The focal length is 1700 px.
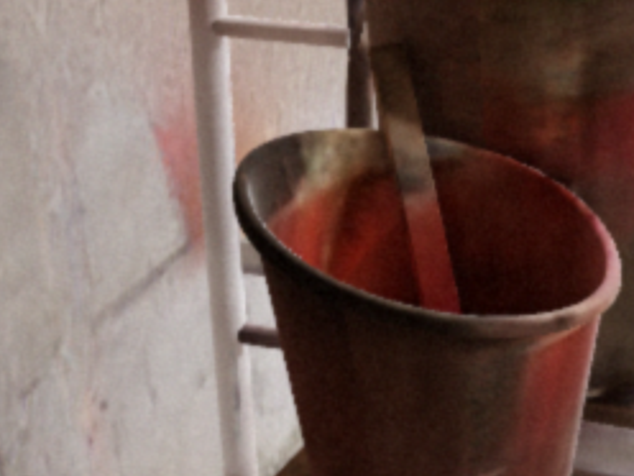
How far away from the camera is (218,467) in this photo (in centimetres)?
271.3

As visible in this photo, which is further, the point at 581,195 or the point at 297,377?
the point at 581,195

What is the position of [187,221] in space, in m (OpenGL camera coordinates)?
(-0.188, 0.025, -2.530)

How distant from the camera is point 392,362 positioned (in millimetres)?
1027

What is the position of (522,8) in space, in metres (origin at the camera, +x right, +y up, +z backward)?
(0.142, 0.159, -1.172)

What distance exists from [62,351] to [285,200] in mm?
1135

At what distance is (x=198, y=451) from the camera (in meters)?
2.642

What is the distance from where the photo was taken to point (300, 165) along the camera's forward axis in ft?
3.909

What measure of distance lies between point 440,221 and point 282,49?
1590 millimetres

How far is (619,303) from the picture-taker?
128.9cm

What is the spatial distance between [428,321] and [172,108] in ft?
4.929

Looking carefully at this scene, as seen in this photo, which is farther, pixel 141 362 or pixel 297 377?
pixel 141 362

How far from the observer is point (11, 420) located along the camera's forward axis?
85.29 inches

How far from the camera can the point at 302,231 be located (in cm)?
119.8

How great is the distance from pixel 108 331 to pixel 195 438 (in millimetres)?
340

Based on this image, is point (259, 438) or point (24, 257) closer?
point (24, 257)

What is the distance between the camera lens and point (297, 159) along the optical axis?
46.81 inches
